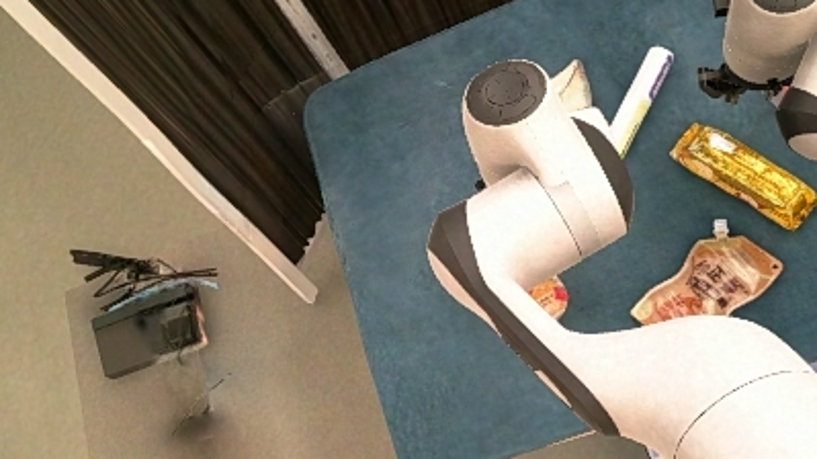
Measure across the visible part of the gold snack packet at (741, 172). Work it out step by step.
Physical size ≈ 20.1 cm
Edges: (683, 137), (809, 213)
Size in pixels = sqrt((809 - 683)^2 + (213 - 137)^2) = 147 px
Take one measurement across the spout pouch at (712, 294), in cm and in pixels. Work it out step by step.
Physical size ≈ 8.8 cm
Edges: (683, 266), (730, 312)
Size in pixels = sqrt((730 - 683)^2 + (312 - 266)^2) = 66 px
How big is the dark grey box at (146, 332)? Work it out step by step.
Physical size ≈ 30.2 cm
Edges: (98, 350), (202, 312)
Size in pixels = sqrt((202 - 98)^2 + (350 - 312)^2) = 111 px
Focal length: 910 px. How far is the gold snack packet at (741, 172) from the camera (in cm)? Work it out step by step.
Distance = focal length * physical size / size in pixels = 910 * 20.1 / 147 = 124.4 cm
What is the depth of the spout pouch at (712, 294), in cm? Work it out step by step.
Distance = focal length * physical size / size in pixels = 910 * 8.8 / 66 = 121.3 cm
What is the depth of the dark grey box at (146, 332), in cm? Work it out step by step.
Distance = focal length * physical size / size in pixels = 910 * 30.2 / 111 = 247.6 cm
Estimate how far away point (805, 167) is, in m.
1.293
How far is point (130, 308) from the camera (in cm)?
237.4
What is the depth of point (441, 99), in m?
1.525
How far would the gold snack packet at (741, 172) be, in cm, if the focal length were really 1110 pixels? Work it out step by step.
Distance = focal length * physical size / size in pixels = 1110 * 20.1 / 147 = 151.8 cm
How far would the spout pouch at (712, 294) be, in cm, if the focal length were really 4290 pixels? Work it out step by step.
Distance = focal length * physical size / size in pixels = 4290 * 8.8 / 66 = 572.0 cm
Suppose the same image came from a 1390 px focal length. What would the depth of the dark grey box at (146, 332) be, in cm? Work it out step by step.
Distance = focal length * physical size / size in pixels = 1390 * 30.2 / 111 = 378.2 cm
